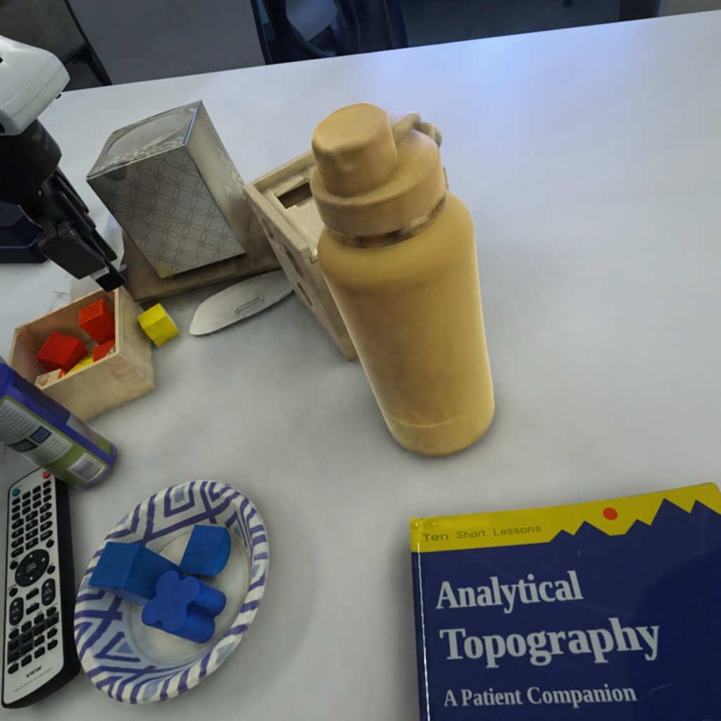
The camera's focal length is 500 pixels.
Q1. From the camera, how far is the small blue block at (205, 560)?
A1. Roughly 0.379 metres

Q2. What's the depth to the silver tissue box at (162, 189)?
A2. Roughly 0.500 metres

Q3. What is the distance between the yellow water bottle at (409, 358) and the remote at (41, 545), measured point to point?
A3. Roughly 0.360 metres

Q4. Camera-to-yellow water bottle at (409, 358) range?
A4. Roughly 0.309 metres

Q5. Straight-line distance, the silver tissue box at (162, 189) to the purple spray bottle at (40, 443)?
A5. Roughly 0.263 metres

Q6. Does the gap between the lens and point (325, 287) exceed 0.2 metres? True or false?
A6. True

